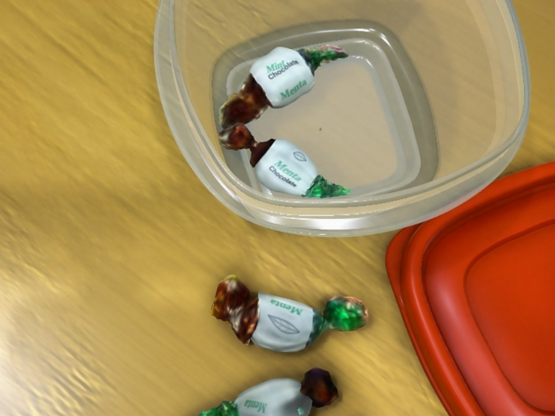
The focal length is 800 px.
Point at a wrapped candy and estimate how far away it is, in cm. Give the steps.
Location: (294, 169)
Edges: (232, 125), (317, 196)
Size in the image = sqrt((317 - 232)^2 + (196 - 125)^2) = 111 px
Physical size: about 4.3 cm
Distance = focal length * physical size / size in the image = 800 * 4.3 / 111 = 31.0 cm
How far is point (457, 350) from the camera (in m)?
0.296
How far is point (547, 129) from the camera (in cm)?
33.3
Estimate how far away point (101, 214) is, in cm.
31.5
